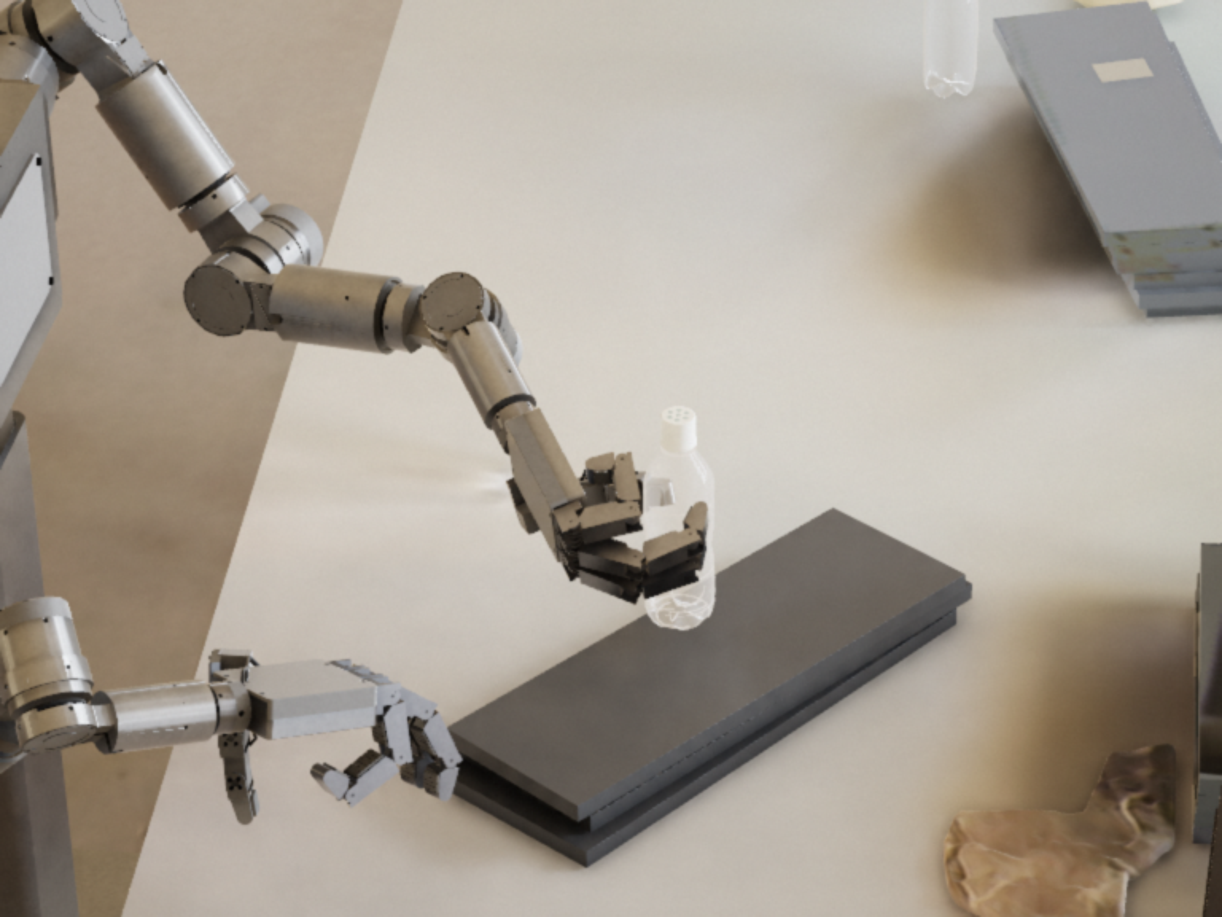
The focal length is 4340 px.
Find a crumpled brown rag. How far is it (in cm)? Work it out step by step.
Pixel: (1025, 854)
Edge pixels: (948, 830), (1173, 830)
Size in the image = 1173 - 948 = 225 px
Actual size ≈ 19.2 cm
Distance = focal length * actual size / size in the image = 4340 * 19.2 / 225 = 370.3 cm
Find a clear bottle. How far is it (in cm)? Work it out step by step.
Pixel: (945, 70)
Edge pixels: (922, 48), (976, 48)
Size in the image = 976 - 922 = 54 px
Actual size ≈ 6.0 cm
Distance = focal length * actual size / size in the image = 4340 * 6.0 / 54 = 482.2 cm
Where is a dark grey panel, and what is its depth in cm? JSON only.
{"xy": [712, 683], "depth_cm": 383.3}
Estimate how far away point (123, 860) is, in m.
4.384
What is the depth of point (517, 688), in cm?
383.3
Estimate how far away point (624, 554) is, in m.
3.760
